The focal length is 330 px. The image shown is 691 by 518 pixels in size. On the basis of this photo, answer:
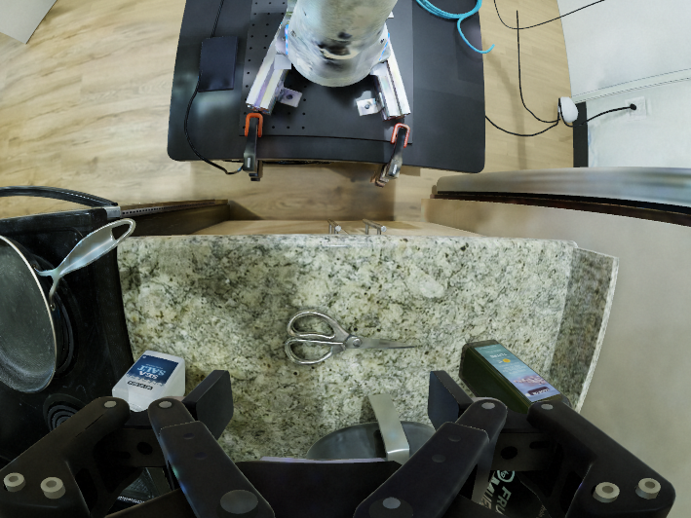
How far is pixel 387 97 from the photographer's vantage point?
0.499 m

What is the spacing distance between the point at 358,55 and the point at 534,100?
4.928ft

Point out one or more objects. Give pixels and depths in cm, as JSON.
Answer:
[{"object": "fridge door", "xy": [676, 199], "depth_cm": 32.4}, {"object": "pan", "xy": [19, 347], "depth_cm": 36.4}, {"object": "kitchen scissors", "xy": [315, 339], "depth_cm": 48.7}, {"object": "flat black box", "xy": [224, 50], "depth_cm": 48.5}]

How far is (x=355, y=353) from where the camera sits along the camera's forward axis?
50.9cm

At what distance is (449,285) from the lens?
0.509 m

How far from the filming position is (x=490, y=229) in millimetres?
871

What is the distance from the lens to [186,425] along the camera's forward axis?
0.066 meters

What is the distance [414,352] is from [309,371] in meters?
0.174

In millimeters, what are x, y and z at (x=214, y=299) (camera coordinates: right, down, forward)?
(-193, 59, 464)

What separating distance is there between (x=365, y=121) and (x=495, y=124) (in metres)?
1.170

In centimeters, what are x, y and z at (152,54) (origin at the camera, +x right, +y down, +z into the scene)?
(-86.6, -93.9, 112.7)

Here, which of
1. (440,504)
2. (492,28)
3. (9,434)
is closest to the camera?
(440,504)

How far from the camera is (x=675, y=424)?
269mm

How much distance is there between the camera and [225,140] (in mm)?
526

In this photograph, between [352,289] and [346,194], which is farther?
[346,194]

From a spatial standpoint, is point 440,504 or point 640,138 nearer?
point 440,504

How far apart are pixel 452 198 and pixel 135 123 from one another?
1.376m

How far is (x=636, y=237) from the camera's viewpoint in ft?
1.287
